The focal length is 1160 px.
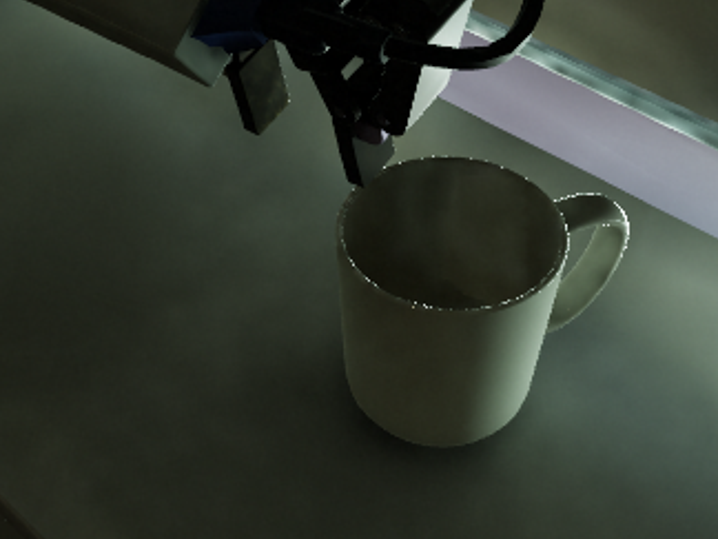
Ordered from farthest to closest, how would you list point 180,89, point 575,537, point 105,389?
point 180,89 → point 105,389 → point 575,537

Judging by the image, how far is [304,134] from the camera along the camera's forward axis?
0.664m

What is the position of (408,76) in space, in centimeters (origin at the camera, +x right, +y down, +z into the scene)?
(1.5, -5.8, 35.4)

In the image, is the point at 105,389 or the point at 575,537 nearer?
the point at 575,537

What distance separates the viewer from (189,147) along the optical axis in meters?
0.655

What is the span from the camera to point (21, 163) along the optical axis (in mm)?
644

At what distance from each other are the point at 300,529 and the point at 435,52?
289 millimetres

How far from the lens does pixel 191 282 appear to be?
1.903 ft

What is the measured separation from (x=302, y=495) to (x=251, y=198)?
19.1cm

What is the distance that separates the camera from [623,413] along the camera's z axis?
0.529 meters

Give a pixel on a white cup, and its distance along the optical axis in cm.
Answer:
(490,293), 53.5 cm

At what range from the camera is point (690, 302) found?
1.891 feet

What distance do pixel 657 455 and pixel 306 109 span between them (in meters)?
0.286

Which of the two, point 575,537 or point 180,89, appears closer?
point 575,537

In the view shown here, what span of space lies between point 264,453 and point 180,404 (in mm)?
48

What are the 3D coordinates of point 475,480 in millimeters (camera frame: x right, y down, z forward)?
(49, 89, 502)

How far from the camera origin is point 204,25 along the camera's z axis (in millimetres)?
239

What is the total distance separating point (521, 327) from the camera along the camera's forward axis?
0.453 meters
